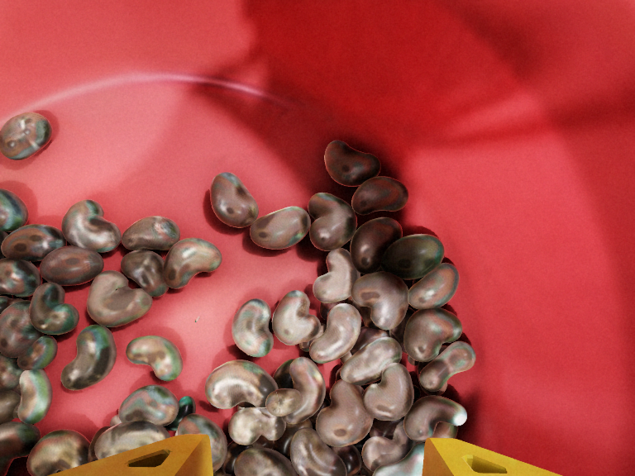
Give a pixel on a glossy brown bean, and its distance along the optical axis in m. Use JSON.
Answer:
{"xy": [331, 209], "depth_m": 0.245}

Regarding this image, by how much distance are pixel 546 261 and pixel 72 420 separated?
0.240 meters

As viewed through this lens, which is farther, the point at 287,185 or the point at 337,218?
the point at 287,185

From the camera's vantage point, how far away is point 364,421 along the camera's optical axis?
222mm

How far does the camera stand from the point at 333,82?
24.8 centimetres

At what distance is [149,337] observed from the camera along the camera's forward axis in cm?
24.3

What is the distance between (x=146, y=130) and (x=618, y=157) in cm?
24.4

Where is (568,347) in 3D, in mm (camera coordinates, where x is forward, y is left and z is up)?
(169, -90, -39)

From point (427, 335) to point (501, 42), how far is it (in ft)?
0.424

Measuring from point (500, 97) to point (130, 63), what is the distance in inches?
8.41

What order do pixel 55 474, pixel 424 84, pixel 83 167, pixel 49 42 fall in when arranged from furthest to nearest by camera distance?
pixel 83 167 > pixel 49 42 > pixel 424 84 > pixel 55 474

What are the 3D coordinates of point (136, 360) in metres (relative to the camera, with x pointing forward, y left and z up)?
(0.240, 0.092, -0.062)

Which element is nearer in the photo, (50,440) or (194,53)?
(50,440)

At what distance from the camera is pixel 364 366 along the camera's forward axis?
0.229 metres

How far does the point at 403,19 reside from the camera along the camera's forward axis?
0.192 m

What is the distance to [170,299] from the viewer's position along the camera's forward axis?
0.258 metres

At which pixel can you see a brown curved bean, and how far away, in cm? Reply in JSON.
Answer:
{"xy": [118, 300], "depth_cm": 24.2}

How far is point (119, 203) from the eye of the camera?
0.899 feet

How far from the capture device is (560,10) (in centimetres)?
13.7
